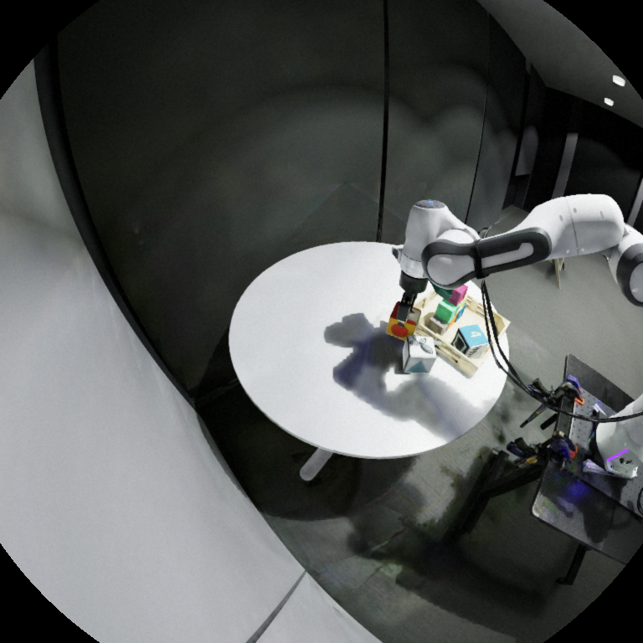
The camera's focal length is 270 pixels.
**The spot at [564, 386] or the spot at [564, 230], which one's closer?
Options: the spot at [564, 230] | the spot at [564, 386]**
the spot at [564, 230]

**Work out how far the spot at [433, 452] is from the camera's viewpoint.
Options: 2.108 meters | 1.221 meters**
1.221 meters

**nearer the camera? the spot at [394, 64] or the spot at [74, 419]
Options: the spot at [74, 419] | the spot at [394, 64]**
the spot at [74, 419]

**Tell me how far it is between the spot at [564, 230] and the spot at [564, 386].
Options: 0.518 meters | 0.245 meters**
0.518 meters

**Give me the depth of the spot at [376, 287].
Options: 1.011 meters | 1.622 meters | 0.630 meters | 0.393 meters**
1.011 meters

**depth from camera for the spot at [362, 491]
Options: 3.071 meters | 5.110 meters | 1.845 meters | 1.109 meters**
1.109 meters

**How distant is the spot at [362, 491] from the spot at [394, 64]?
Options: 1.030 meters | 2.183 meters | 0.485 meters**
2.183 meters

